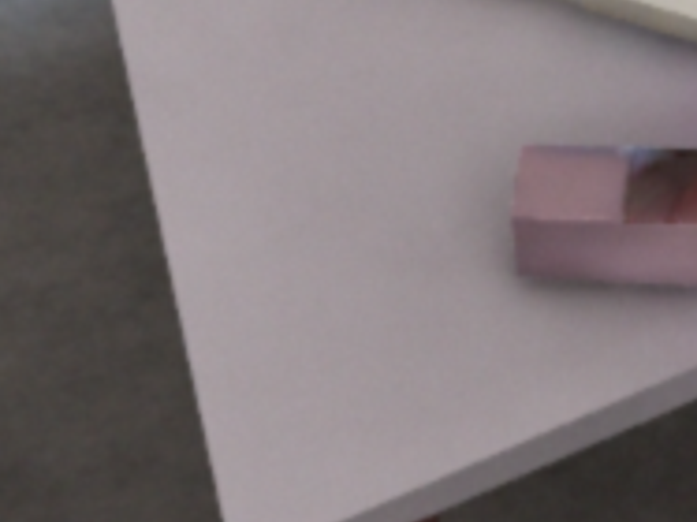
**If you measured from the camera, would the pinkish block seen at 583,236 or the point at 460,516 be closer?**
the pinkish block seen at 583,236

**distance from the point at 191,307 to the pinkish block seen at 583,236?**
approx. 19.3 cm

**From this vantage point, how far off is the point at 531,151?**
approx. 84.5 cm

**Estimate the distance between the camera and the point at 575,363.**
approx. 83.4 cm

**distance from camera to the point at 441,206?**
approx. 89.6 cm

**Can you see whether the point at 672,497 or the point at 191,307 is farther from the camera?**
the point at 672,497

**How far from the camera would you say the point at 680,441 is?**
approx. 173.5 cm

